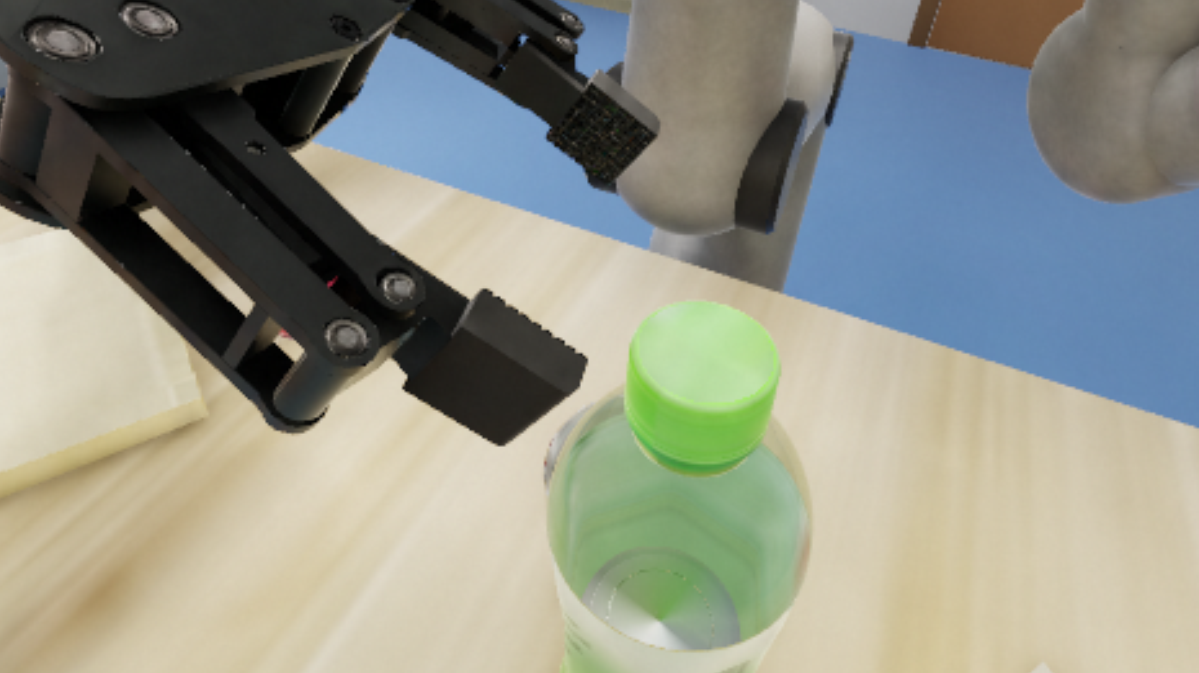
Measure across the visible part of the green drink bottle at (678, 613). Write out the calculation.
True size ≈ 5.1 cm
Edge pixels: (557, 588), (775, 634)
Size in the image = √((775 − 557)² + (634 − 588)²) = 223 px
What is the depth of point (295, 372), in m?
0.079
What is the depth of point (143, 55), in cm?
7.8
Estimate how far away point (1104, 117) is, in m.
0.408
